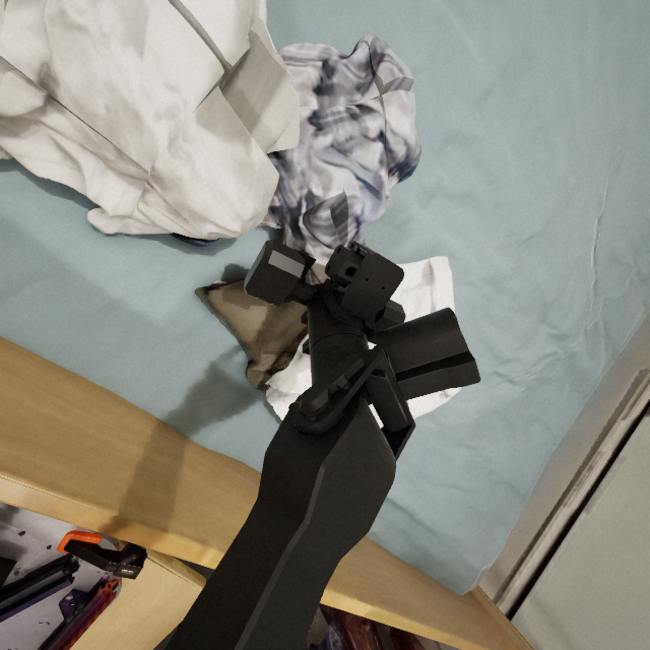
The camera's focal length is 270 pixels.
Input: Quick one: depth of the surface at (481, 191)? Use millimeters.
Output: 530
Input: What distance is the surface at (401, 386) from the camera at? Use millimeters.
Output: 191
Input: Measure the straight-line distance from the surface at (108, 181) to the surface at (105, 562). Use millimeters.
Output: 455
